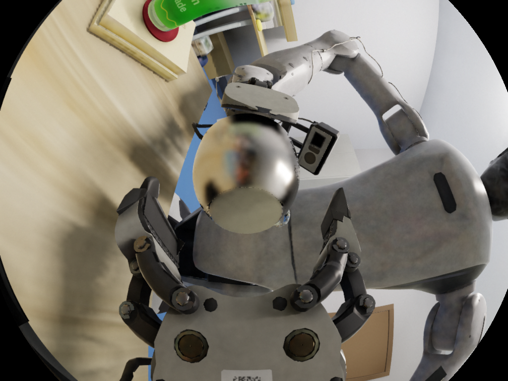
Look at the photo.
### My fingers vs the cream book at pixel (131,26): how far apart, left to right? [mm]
left by 144

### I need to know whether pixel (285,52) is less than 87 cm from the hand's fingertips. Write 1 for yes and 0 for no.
1

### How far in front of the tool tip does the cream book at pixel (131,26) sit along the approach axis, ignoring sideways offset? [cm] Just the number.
14.8

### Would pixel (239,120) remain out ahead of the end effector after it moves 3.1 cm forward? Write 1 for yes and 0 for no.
0

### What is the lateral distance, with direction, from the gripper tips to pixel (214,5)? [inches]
left by 1.6

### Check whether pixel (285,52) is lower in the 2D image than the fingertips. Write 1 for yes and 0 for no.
0

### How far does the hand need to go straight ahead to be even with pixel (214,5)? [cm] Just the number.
17.3

